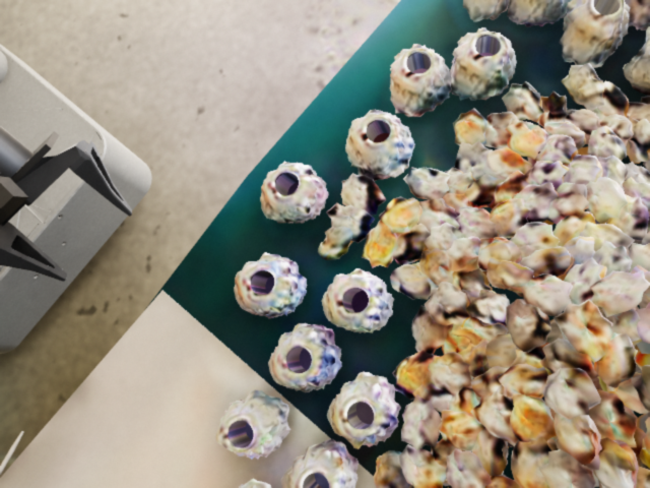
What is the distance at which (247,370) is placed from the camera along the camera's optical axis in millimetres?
368

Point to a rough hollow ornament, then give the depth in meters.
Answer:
[244, 435], 0.343 meters

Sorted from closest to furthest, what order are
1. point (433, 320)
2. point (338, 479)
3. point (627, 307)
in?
point (627, 307) < point (338, 479) < point (433, 320)

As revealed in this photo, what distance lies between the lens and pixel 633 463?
260 mm

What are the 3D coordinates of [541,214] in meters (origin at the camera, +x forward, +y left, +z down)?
(0.322, -0.120, -0.017)

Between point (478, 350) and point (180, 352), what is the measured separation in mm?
188

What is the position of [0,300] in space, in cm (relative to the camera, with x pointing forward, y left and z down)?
(105.0, 58.9, 10.2)

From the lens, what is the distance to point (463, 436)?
0.988 feet

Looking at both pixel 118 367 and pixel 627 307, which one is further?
pixel 118 367

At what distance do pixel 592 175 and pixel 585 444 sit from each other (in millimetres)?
142

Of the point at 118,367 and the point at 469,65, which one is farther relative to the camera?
the point at 118,367

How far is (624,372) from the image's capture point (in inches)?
10.56

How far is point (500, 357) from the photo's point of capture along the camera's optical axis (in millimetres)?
309

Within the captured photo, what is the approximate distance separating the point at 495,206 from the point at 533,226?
2.8 centimetres

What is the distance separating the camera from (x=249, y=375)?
36.7 cm

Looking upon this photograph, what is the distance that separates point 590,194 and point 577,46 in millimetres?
101

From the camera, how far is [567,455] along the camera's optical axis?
0.265 m

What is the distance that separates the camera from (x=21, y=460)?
379 millimetres
